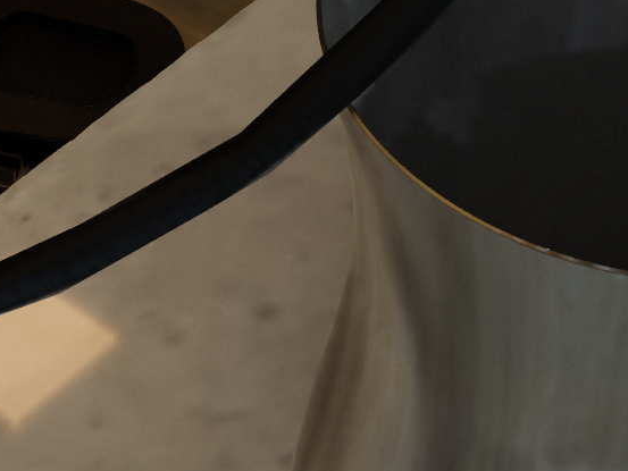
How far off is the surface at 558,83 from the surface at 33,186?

167 millimetres.

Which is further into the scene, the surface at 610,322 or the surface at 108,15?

The surface at 108,15.

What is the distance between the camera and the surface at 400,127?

360 millimetres.

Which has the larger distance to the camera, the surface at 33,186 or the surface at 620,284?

The surface at 33,186.

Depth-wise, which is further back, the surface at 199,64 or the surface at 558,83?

The surface at 199,64.

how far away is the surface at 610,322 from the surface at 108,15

462 millimetres.

